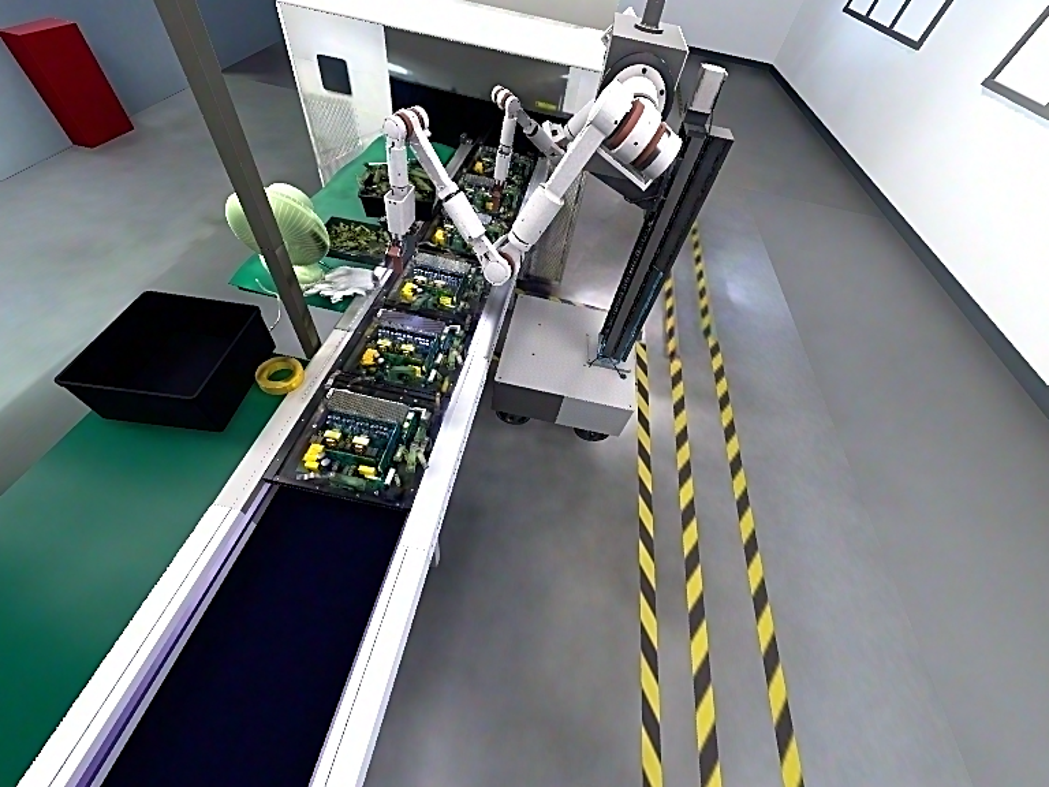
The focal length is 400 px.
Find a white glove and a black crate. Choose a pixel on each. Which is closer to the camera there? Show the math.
White glove: at (348, 284), depth ≈ 118.1 cm
Black crate: at (197, 350), depth ≈ 98.9 cm
Compare the depths: 98.9 < 118.1
Closer to the camera: black crate
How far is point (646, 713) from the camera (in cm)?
130.6
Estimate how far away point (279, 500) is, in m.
0.880
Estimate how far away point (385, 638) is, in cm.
68.5
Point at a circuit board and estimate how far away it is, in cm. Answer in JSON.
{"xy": [381, 443], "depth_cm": 92.7}
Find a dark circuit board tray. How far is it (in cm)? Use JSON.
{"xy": [477, 299], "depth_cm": 126.8}
